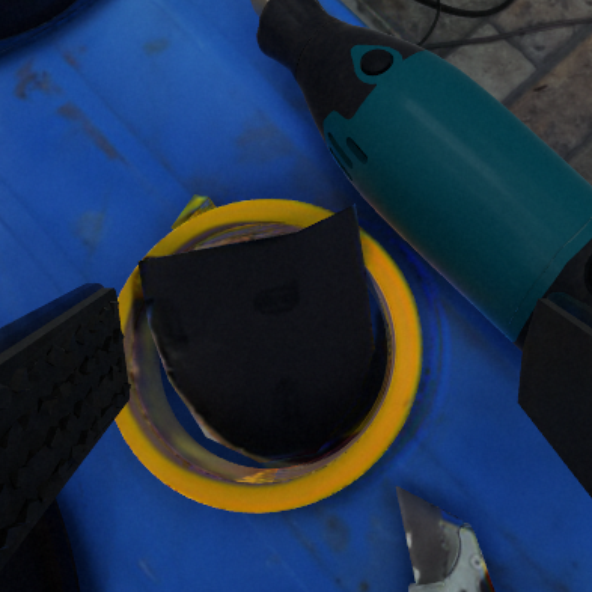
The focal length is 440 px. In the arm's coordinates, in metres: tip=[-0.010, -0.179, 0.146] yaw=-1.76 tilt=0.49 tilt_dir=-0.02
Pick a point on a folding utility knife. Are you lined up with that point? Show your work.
Folding utility knife: pixel (457, 568)
Spot straight below the gripper: (339, 355)
Error right in the image ~ 0.037 m
Error up in the image ~ -0.066 m
Image right, in the arm's axes = (cos(yaw), sin(yaw)) = (cos(-1.76), sin(-1.76)) = (-0.188, -0.982)
Image up, in the arm's axes = (-sin(yaw), cos(yaw)) = (0.982, -0.188)
Move = error right * image right + error up * image up = 0.037 * (-0.188, -0.982) + (-0.066) * (0.982, -0.188) = (-0.072, -0.024) m
Target = tip + move = (-0.010, -0.179) + (-0.072, -0.024) = (-0.082, -0.203) m
Length of the move = sqrt((-0.072)**2 + (-0.024)**2) = 0.076 m
Lined up (within 0.02 m)? 0.076 >= 0.02, so no
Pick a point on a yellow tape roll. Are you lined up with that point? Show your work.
Yellow tape roll: pixel (214, 475)
Spot straight below the gripper: (339, 355)
Error right in the image ~ -0.037 m
Error up in the image ~ -0.037 m
Image right, in the arm's axes = (cos(yaw), sin(yaw)) = (cos(-1.76), sin(-1.76)) = (-0.188, -0.982)
Image up, in the arm's axes = (-sin(yaw), cos(yaw)) = (0.982, -0.188)
Move = error right * image right + error up * image up = -0.037 * (-0.188, -0.982) + (-0.037) * (0.982, -0.188) = (-0.029, 0.043) m
Target = tip + move = (-0.010, -0.179) + (-0.029, 0.043) = (-0.039, -0.136) m
Length of the move = sqrt((-0.029)**2 + 0.043**2) = 0.052 m
Lined up (within 0.02 m)? 0.052 >= 0.02, so no
